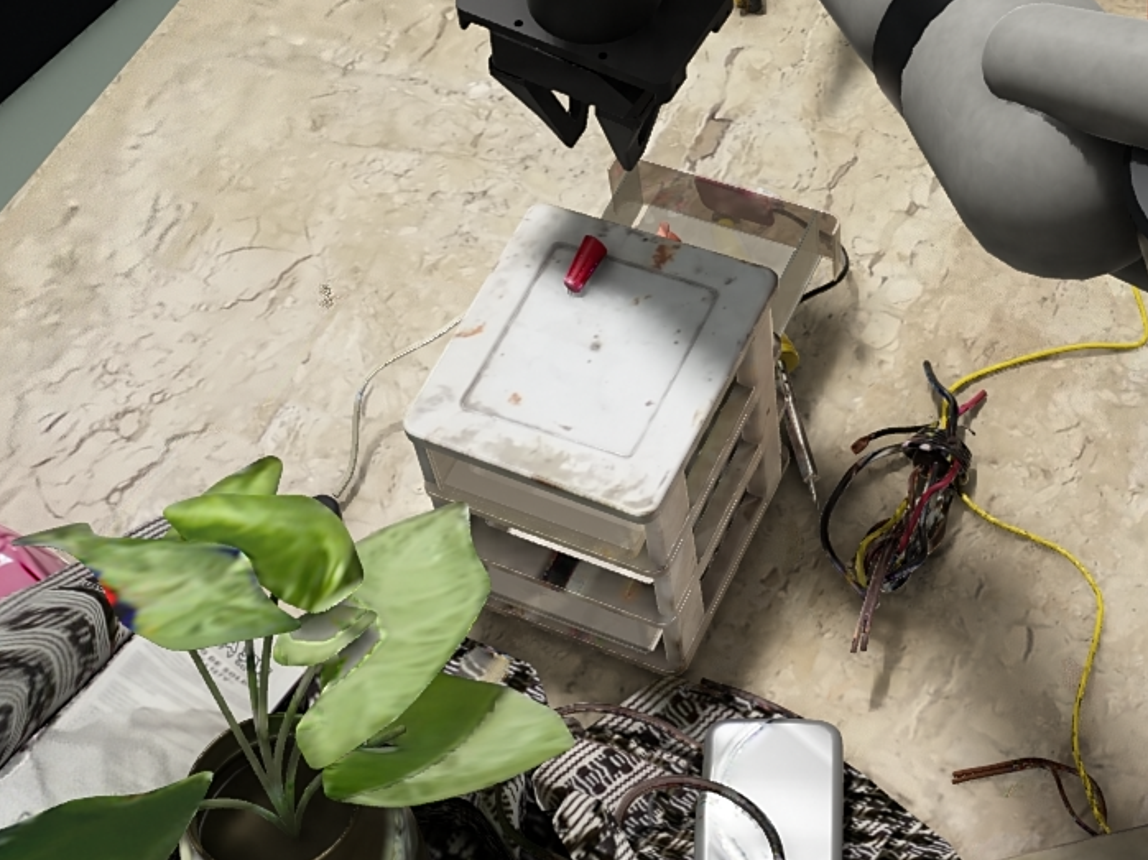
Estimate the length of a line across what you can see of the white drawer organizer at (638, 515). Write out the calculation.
Real size: about 24.6 cm
Edge pixels: (527, 623), (697, 173)
Size in the image = sqrt((697 - 527)^2 + (623 - 173)^2) = 481 px
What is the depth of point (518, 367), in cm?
100.0
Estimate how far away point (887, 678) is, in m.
1.062
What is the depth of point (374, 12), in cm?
134.3
